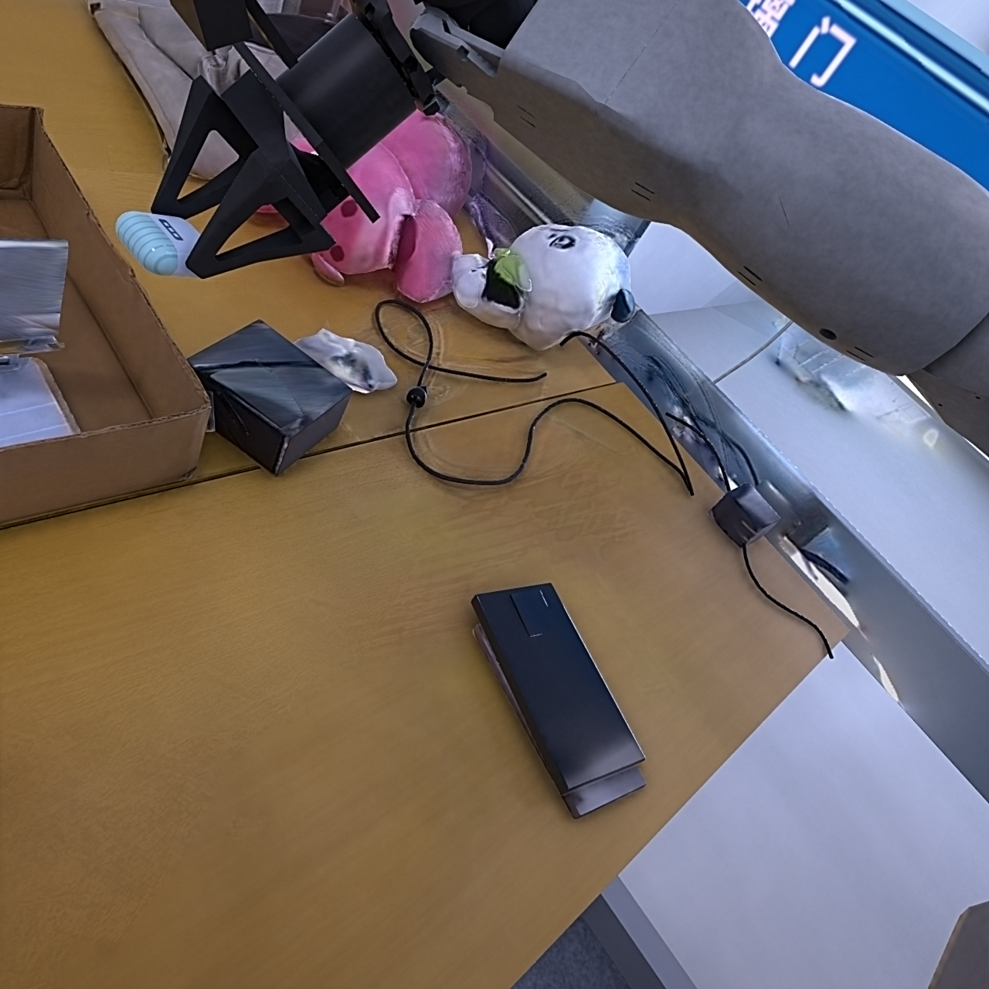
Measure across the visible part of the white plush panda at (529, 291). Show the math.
True size: about 19.7 cm
Endpoints: (469, 312), (627, 258)
Size in pixels = sqrt((627 - 469)^2 + (312 - 258)^2) = 167 px
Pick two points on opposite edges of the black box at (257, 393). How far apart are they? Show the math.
True size: about 11.5 cm
Endpoints: (201, 350), (320, 441)
Size in pixels = sqrt((320 - 201)^2 + (441 - 350)^2) = 150 px
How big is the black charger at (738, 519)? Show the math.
True size: about 5.9 cm
Endpoints: (724, 532), (762, 497)
Size in pixels = sqrt((762 - 724)^2 + (532 - 497)^2) = 52 px
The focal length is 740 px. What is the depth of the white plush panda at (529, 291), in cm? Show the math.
Depth = focal length * true size / size in pixels = 740 * 19.7 / 167 = 87.3 cm
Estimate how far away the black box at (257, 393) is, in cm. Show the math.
Depth = focal length * true size / size in pixels = 740 * 11.5 / 150 = 56.7 cm
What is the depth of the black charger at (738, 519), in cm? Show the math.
Depth = focal length * true size / size in pixels = 740 * 5.9 / 52 = 84.0 cm
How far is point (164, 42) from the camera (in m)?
0.91
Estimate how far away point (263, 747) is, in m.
0.45
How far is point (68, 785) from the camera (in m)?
0.39
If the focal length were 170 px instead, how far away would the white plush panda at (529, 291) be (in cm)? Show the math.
Depth = focal length * true size / size in pixels = 170 * 19.7 / 167 = 20.1 cm
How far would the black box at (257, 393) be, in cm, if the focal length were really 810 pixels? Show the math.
Depth = focal length * true size / size in pixels = 810 * 11.5 / 150 = 62.1 cm
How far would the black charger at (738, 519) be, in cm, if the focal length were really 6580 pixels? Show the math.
Depth = focal length * true size / size in pixels = 6580 * 5.9 / 52 = 746.6 cm
